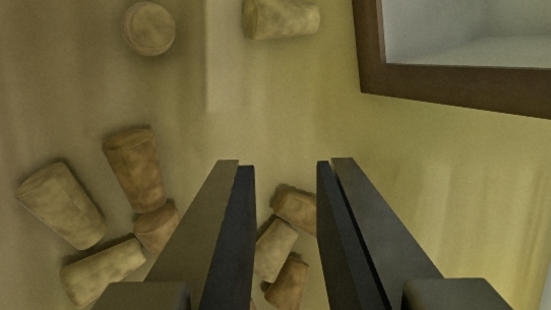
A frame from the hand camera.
From this vantage point, how far off is the pale cork @ (x=100, y=270) in inches? It's about 7.0 inches away.
Now find how far the pale cork @ (x=100, y=270) is from the light tan cork @ (x=150, y=21). (Unit: inches) approx 4.5 inches
Which is farther out, the light tan cork @ (x=150, y=21) or the brown cork @ (x=139, y=181)? The more distant is the brown cork.
Given point (x=79, y=306) and point (x=402, y=275), return the one farther from the camera. I think point (x=79, y=306).
What is the distance between the camera and point (x=303, y=9) in inches? The camera is 7.1 inches from point (x=303, y=9).
I'm checking: point (x=383, y=94) further than 20 inches from the camera? Return a boolean. false
Which of point (x=64, y=186) and point (x=496, y=294) is at the front, depth-wise? Point (x=496, y=294), it seems.
